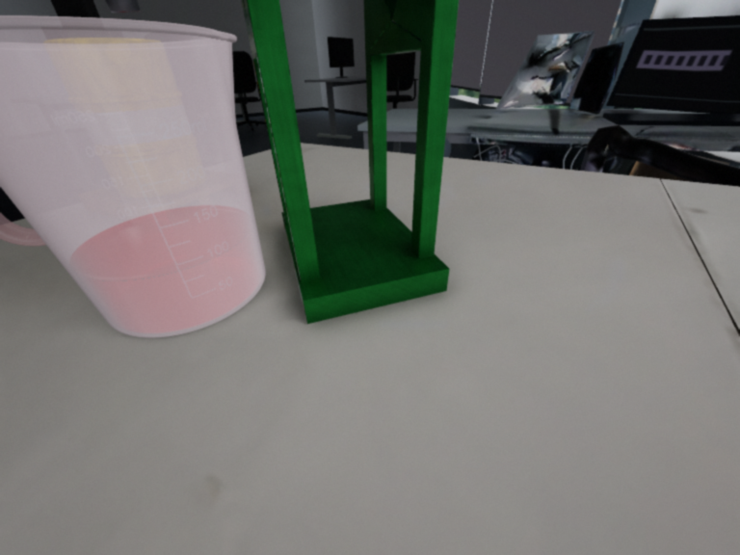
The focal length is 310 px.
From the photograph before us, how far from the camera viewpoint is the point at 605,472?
76mm

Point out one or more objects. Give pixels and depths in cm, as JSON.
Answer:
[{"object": "cradle", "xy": [386, 255], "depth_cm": 14.1}, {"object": "translucent cup", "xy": [186, 257], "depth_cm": 10.4}]

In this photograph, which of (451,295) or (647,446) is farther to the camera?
(451,295)

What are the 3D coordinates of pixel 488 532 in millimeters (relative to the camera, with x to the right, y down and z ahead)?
(26, 55, 67)

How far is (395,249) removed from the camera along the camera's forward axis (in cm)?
14.6

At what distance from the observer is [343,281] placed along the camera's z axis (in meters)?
0.125

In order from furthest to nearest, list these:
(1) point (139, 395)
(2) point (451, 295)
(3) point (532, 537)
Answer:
(2) point (451, 295), (1) point (139, 395), (3) point (532, 537)

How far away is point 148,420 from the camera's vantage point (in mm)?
91

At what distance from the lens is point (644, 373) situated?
99 millimetres

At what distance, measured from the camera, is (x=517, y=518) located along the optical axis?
0.069m

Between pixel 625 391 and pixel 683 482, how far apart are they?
0.025 meters

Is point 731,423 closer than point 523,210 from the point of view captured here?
Yes

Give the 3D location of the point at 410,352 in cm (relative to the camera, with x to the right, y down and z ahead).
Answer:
(1.4, 2.6, 11.0)

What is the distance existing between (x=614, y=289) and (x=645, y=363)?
0.043 metres

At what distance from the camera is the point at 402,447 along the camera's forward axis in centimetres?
8.2

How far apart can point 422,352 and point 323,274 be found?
5.2 centimetres

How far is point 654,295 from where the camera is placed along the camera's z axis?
0.431 ft

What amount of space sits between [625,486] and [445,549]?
46mm
